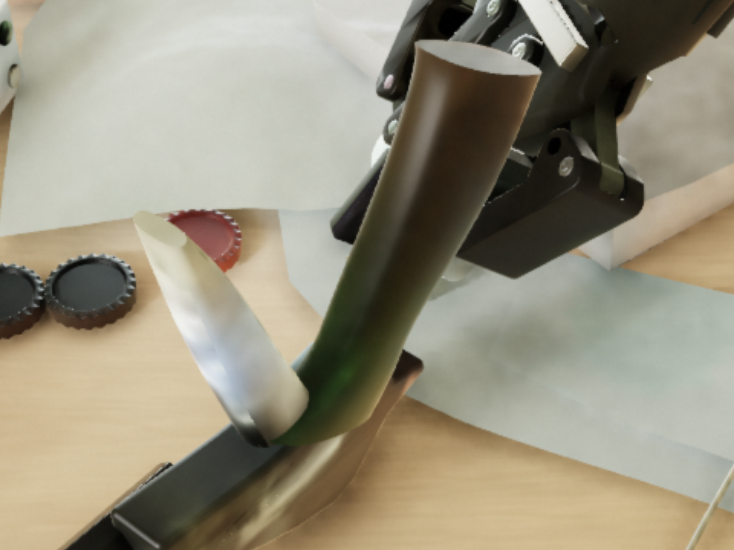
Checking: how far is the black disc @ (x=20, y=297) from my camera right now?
Looking through the camera, the black disc @ (x=20, y=297) is about 522 millimeters away.
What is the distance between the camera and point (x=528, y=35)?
In this image, the depth of point (x=528, y=35) is roughly 463 millimeters.
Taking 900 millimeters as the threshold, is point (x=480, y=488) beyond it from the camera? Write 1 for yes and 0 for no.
0
